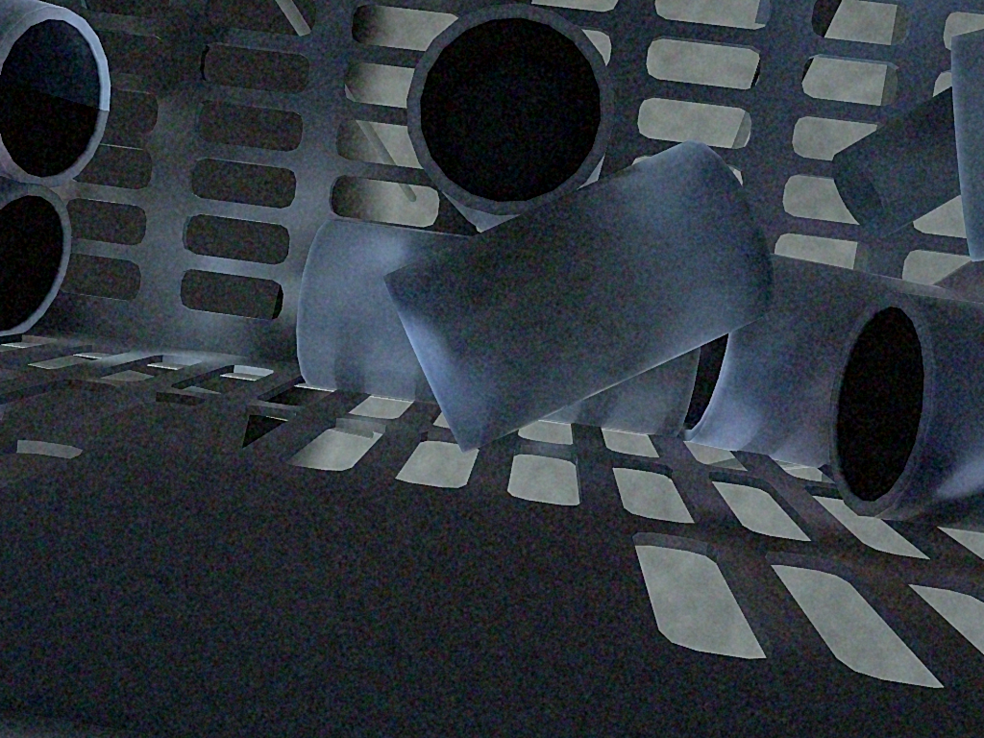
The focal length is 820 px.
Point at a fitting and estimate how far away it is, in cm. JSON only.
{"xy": [478, 323], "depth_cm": 14.2}
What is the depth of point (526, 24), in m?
0.167
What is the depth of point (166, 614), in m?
0.079
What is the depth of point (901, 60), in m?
0.213
